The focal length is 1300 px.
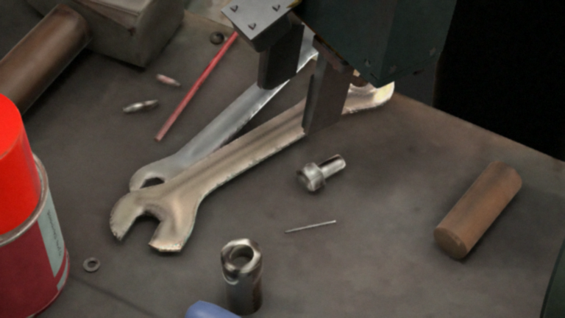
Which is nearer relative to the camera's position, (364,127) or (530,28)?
(364,127)

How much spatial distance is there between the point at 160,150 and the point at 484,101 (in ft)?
1.57

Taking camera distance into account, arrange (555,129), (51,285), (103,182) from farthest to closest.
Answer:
(555,129)
(103,182)
(51,285)

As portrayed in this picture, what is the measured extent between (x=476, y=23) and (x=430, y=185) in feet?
1.26

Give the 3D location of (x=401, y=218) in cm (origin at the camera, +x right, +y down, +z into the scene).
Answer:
(6.7, 3.4, 73.5)

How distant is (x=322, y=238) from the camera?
2.390 ft

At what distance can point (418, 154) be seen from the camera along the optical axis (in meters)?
0.76

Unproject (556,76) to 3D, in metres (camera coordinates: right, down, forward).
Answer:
(0.233, -0.070, 1.100)

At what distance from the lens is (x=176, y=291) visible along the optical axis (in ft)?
2.33

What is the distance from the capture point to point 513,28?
1.08 metres

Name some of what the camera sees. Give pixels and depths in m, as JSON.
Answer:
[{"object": "flat wrench", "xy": [224, 164], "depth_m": 0.751}, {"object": "short brown cylinder", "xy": [482, 196], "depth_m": 0.715}, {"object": "thin red rod", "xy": [213, 62], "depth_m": 0.806}, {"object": "metal socket", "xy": [233, 260], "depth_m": 0.681}, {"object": "short silver bolt", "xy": [314, 176], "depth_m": 0.738}]

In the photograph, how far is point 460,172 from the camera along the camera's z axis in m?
0.75

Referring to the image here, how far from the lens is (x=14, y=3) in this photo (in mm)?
848

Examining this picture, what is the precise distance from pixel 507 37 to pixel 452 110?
12.5cm

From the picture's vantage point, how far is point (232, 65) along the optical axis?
0.81m

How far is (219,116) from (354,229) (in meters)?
0.11

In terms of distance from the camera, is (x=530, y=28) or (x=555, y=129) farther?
(x=555, y=129)

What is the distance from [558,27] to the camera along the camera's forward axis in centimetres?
105.8
